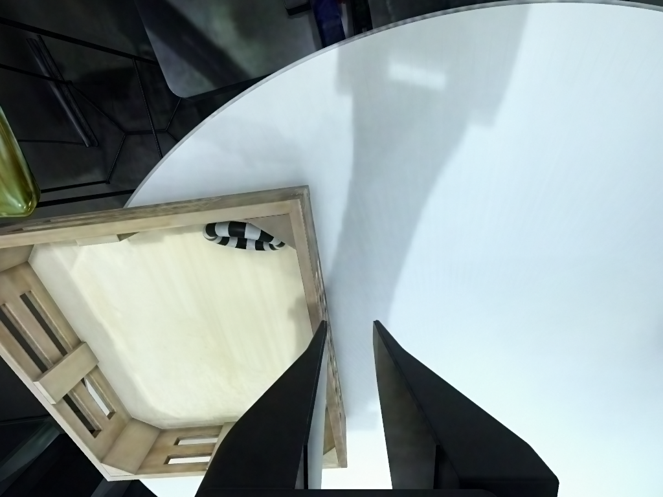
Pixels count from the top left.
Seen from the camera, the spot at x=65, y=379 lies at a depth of 25.4 cm.
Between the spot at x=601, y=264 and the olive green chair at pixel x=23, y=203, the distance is 97.0 cm.
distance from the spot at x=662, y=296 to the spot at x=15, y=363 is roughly 60.0 cm
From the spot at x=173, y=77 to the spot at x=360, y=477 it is 57.9 cm.
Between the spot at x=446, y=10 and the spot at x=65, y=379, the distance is 45.2 cm.
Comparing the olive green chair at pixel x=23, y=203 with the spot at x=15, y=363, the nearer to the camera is the spot at x=15, y=363.
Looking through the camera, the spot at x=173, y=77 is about 27.6 cm away.
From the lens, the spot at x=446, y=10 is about 16.5 cm away.
